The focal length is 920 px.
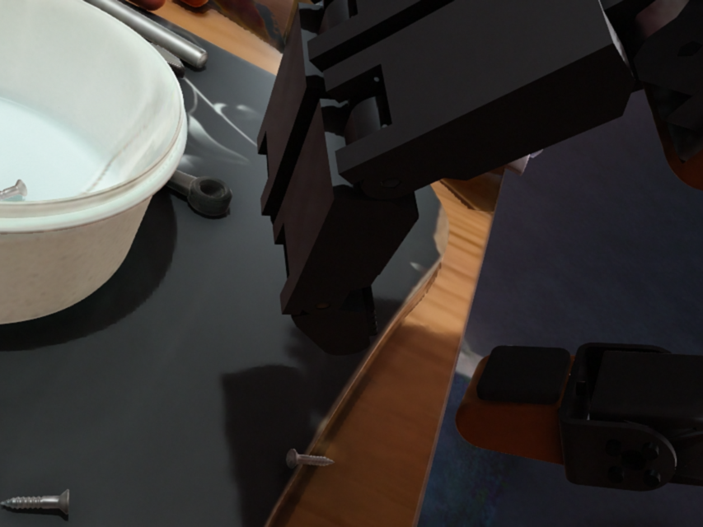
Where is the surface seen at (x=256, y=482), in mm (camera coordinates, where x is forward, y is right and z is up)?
(289, -30, -69)

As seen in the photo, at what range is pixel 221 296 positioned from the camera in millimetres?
343

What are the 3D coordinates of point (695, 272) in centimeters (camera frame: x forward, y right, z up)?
(208.2, 77.4, -2.1)

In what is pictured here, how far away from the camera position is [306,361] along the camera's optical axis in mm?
336

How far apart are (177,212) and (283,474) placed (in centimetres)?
12.4

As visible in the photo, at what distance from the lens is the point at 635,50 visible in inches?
5.98

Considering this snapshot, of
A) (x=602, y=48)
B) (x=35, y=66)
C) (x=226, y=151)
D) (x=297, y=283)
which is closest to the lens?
(x=602, y=48)

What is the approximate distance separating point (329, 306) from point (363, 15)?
0.070m

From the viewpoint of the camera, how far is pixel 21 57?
14.40 inches

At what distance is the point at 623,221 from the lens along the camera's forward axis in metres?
2.132

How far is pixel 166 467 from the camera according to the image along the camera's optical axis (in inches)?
11.05

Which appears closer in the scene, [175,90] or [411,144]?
[411,144]

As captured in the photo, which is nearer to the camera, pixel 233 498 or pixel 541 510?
pixel 233 498

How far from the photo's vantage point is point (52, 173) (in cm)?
35.3

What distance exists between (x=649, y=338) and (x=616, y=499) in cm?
46.0

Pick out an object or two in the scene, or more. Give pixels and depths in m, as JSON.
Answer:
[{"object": "small dark spanner", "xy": [183, 184], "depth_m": 0.372}, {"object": "small screw", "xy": [320, 461], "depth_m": 0.301}]

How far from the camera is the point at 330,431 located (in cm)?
33.2

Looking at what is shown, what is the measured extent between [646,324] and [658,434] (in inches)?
67.58
